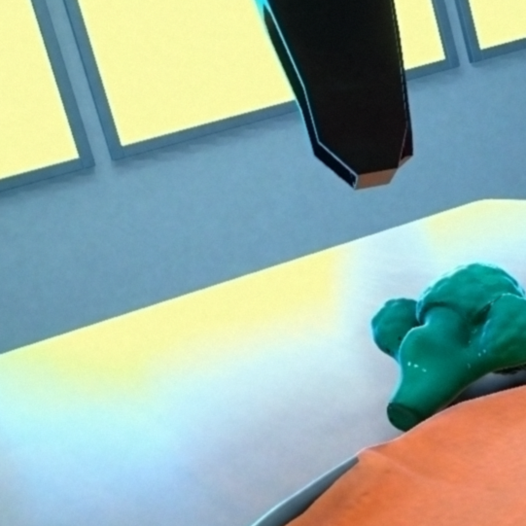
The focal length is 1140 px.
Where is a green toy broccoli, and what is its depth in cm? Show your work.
Pixel: (434, 364)
Edge pixels: (443, 274), (484, 376)
Size in pixels = √((484 - 443)² + (376 - 274)²) = 110 px
Physical size ≈ 2.9 cm
Distance = focal length × physical size / size in pixels = 1140 × 2.9 / 110 = 30.1 cm
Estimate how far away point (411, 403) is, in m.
0.286
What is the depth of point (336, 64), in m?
0.141
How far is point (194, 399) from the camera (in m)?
0.387
